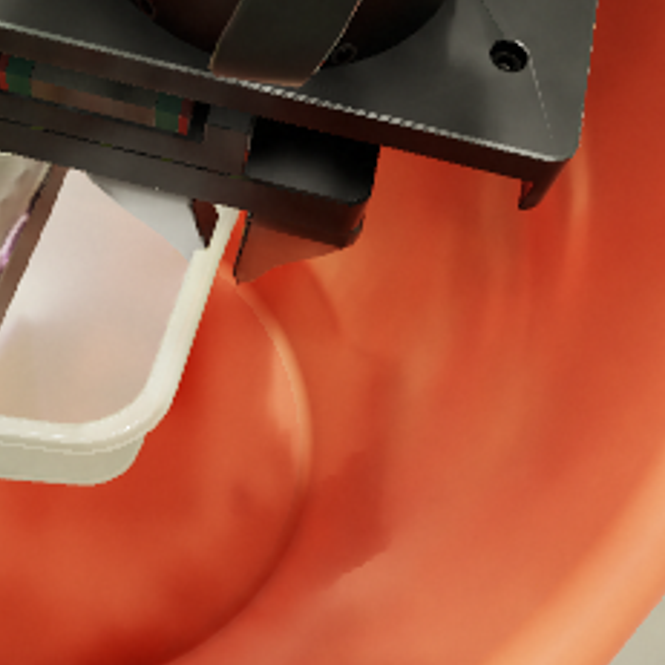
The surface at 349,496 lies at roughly 271 mm from the camera.
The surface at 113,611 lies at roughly 287 mm from the camera.
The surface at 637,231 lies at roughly 182 mm from the camera.
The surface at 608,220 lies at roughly 194 mm from the camera.
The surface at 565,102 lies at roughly 143 mm from the camera.
